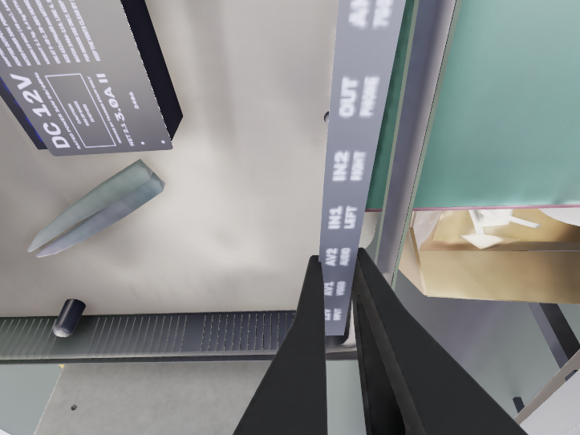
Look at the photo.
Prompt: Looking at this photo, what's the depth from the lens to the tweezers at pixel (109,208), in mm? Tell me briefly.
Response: 191 millimeters, roughly.

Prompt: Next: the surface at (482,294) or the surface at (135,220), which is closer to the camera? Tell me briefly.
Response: The surface at (135,220), by the look of it.

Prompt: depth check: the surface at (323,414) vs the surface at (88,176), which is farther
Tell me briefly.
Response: The surface at (88,176), I'd say.

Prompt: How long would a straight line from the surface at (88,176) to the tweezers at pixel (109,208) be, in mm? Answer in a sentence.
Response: My estimate is 18 millimeters.

